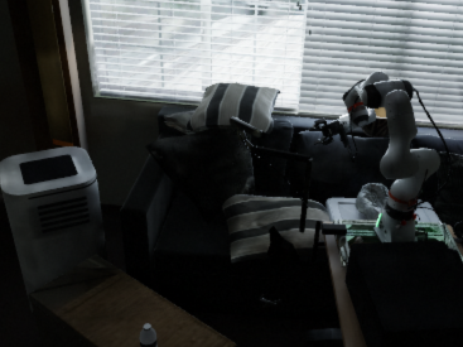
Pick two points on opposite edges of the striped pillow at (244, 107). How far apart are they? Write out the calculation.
Physical size ≈ 39.8 cm
Opposite edges: (198, 106), (273, 108)
Size in the image = √((273 - 198)² + (108 - 106)²) = 75 px
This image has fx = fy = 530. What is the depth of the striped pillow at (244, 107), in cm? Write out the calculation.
Distance from the camera = focal length × physical size / size in the image = 530 × 39.8 / 75 = 281.3 cm
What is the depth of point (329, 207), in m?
2.745
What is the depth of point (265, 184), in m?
3.063
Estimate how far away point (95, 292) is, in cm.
237.8
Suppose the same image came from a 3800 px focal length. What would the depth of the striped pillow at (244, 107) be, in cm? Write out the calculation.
Distance from the camera = focal length × physical size / size in the image = 3800 × 39.8 / 75 = 2016.5 cm
